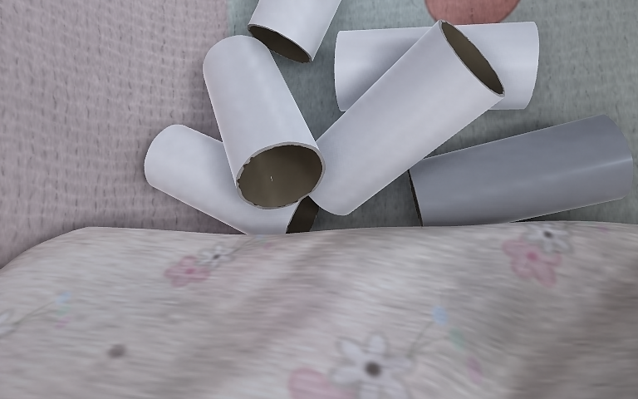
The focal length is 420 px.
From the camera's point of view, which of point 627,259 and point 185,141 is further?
point 185,141

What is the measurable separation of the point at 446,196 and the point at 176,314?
0.425 feet

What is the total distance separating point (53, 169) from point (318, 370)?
18.4cm

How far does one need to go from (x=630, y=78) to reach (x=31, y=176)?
0.32 meters

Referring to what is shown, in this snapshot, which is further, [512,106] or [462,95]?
[512,106]

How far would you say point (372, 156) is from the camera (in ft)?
0.65

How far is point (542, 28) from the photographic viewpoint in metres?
0.24

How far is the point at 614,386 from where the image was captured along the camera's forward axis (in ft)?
0.45

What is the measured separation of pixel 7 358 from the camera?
14.0 cm

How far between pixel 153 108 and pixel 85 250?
123 millimetres

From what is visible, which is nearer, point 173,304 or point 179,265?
point 173,304

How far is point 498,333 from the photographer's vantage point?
157 mm

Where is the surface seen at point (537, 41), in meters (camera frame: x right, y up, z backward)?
(0.103, 0.074, -0.198)

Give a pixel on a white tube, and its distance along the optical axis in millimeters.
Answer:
(427, 71), 171 millimeters

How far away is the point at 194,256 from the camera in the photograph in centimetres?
18.6

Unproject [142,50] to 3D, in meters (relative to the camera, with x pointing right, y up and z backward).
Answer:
(-0.116, 0.098, -0.277)

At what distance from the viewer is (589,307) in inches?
6.43

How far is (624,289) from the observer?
0.17 m
